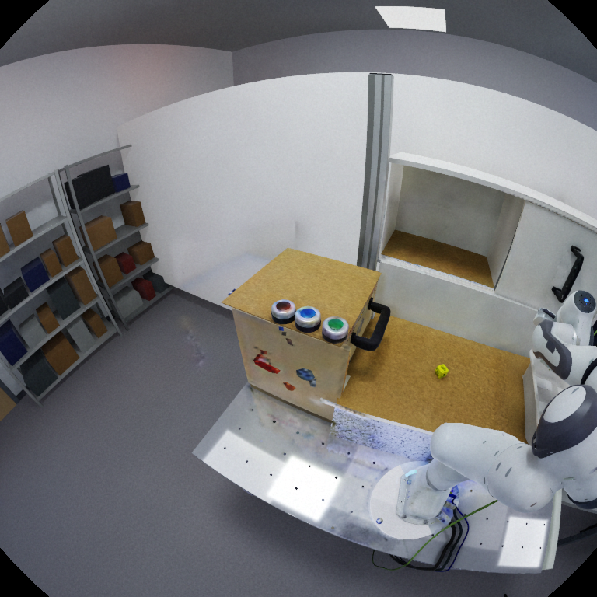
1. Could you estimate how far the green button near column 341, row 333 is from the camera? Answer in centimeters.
66.4 centimeters.
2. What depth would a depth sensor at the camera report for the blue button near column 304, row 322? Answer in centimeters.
69.7 centimeters.
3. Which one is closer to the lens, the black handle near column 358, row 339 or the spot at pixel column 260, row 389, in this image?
The black handle near column 358, row 339.
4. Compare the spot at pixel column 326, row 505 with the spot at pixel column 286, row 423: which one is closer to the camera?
The spot at pixel column 326, row 505.
